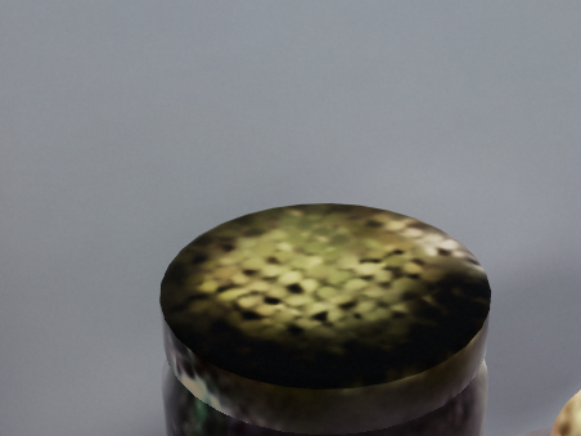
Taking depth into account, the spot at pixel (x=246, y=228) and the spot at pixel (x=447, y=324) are 52 mm apart.
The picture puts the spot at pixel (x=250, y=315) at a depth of 260 mm.
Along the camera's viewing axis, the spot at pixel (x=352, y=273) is 272 mm out.
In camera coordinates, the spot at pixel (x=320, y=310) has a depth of 261 mm.
